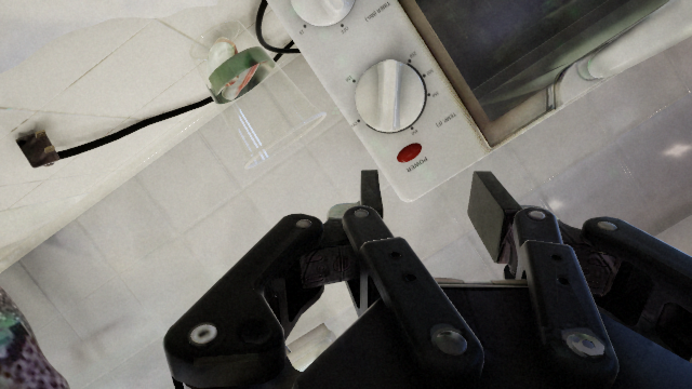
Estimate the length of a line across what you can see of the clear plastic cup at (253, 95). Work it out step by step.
Physical size ~ 13.0 cm
Opposite edges: (207, 29), (288, 145)
Size in pixels = sqrt((288 - 207)**2 + (145 - 29)**2) = 141 px
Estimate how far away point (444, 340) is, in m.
0.07
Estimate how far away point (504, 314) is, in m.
0.09
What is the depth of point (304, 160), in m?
0.54
